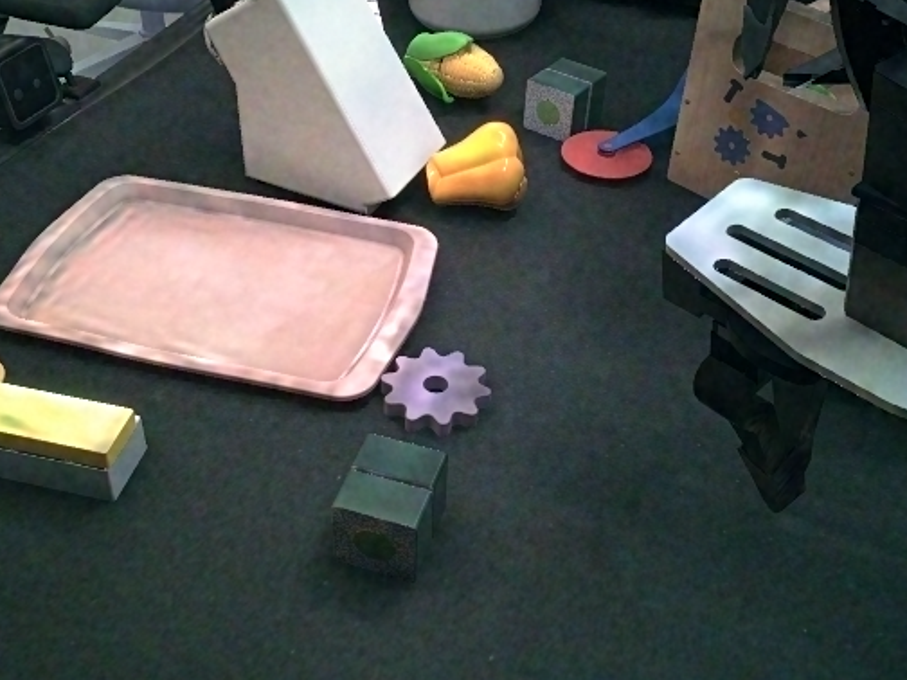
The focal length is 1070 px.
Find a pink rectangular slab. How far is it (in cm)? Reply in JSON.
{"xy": [267, 261], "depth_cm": 61.7}
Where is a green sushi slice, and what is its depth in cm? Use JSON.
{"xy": [380, 513], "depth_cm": 43.2}
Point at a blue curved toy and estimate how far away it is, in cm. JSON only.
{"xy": [648, 132], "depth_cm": 71.3}
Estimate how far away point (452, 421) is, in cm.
51.8
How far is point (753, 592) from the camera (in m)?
0.45
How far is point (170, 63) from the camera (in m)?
0.81
